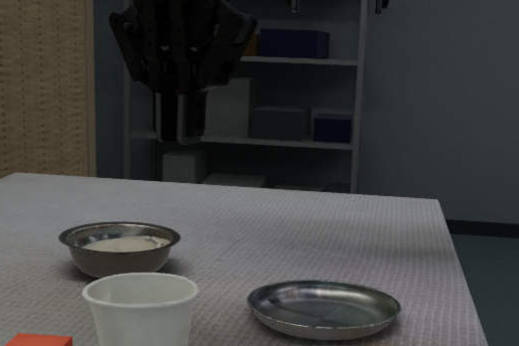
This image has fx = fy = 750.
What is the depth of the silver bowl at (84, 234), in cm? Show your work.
True size ≈ 11.5 cm
Edges: (70, 253), (178, 242)
Size in pixels = √((178 − 70)² + (253 − 242)²) = 109 px
Distance = focal length × true size ÷ size in pixels = 750 × 11.5 ÷ 109 = 79.1 cm
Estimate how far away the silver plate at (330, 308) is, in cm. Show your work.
True size ≈ 13.8 cm
Edges: (252, 309), (401, 309)
Size in pixels = 401 − 252 = 149 px
Distance = focal length × true size ÷ size in pixels = 750 × 13.8 ÷ 149 = 69.5 cm
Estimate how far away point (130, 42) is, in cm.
58.1
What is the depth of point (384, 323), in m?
0.66
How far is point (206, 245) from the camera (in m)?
0.95
